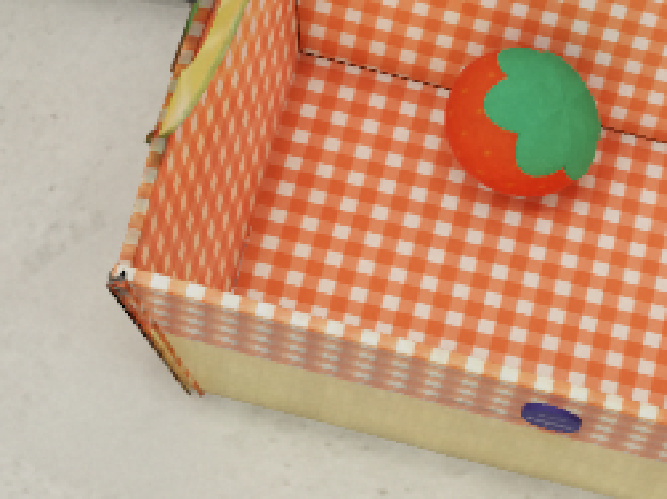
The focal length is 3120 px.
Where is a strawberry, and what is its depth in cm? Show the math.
Position in the image: (535, 120)
Edge pixels: (443, 122), (600, 122)
Size in pixels = 600 - 443 = 157 px
Actual size: about 5.2 cm
Distance from the camera = focal length * actual size / size in pixels = 3120 * 5.2 / 157 = 103.3 cm
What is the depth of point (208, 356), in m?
0.959
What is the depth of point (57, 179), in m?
1.036
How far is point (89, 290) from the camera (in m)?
1.015
